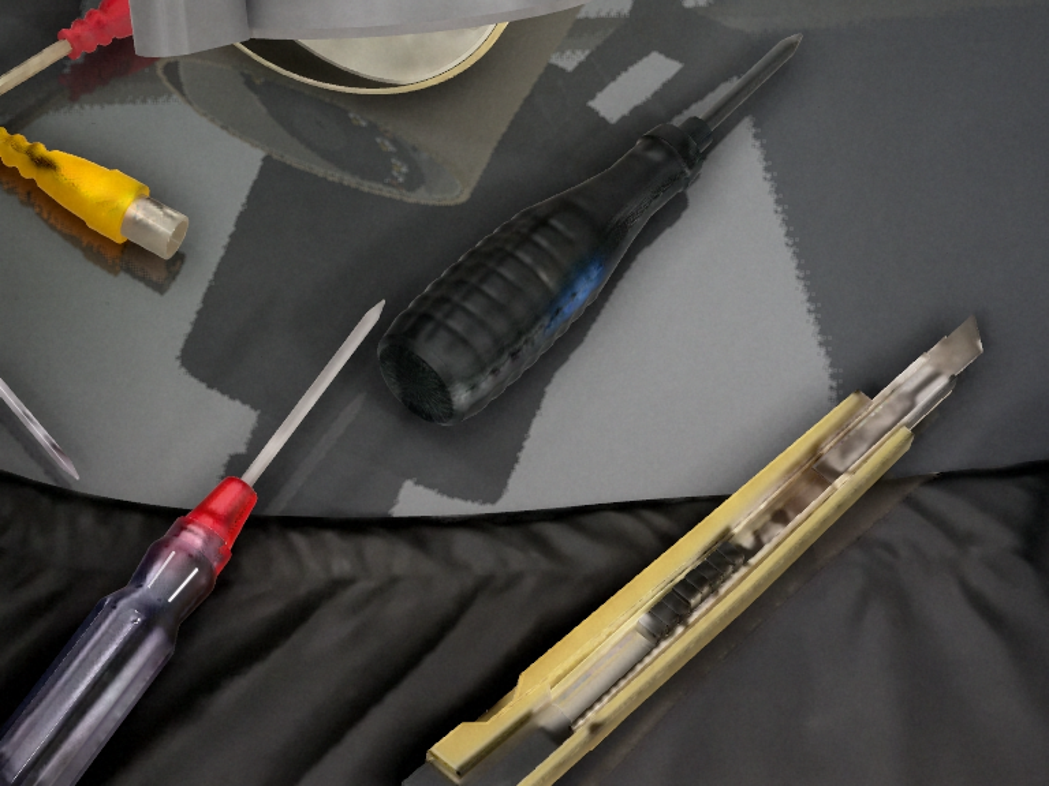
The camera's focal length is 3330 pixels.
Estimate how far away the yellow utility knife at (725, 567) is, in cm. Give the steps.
Physical size ≈ 1.8 cm
Edges: (692, 528), (753, 600)
Apparent size = √((753 − 692)² + (600 − 528)²) = 94 px
Depth = focal length × physical size / apparent size = 3330 × 1.8 / 94 = 63.8 cm
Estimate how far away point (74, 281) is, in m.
0.65
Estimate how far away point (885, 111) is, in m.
0.69
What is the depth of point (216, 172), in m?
0.66
